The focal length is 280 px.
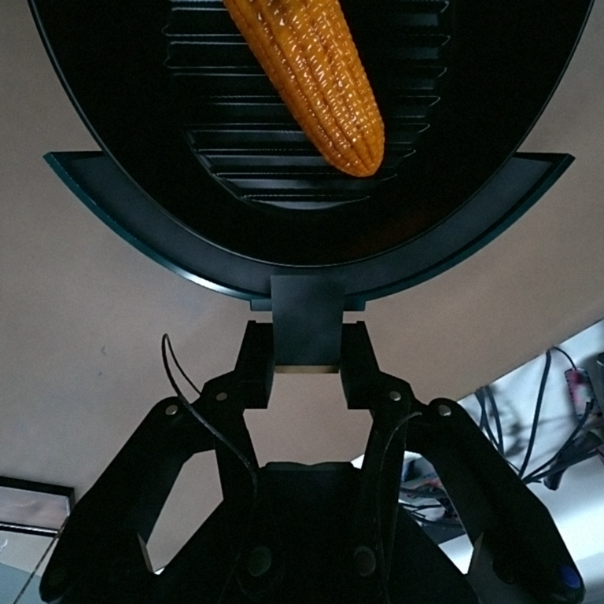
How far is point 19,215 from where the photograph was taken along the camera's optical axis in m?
0.244

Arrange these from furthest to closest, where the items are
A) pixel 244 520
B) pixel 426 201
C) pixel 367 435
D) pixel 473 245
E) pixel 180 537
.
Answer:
pixel 180 537, pixel 367 435, pixel 426 201, pixel 473 245, pixel 244 520

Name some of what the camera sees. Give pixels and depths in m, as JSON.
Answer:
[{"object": "corn", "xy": [293, 50], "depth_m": 0.130}]

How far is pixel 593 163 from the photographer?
8.97 inches

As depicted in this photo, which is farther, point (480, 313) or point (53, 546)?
point (53, 546)

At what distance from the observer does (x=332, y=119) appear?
0.145 m

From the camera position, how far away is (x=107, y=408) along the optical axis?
34.8 cm

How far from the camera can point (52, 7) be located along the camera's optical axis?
0.317 feet

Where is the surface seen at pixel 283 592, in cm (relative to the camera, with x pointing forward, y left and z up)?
(6.8, 0.4, -7.0)

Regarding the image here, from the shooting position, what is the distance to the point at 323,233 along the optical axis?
0.177 m

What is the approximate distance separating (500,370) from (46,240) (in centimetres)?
48.2

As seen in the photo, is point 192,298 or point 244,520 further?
point 192,298

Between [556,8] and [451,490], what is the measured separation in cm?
17.9

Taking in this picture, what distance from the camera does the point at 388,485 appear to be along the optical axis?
84 mm

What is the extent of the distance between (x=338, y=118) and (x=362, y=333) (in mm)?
113

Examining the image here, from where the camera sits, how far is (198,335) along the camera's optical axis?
30.1 centimetres

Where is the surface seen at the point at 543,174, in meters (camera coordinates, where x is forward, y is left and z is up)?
(0.112, -0.096, 0.051)

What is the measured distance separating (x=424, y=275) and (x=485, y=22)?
129mm
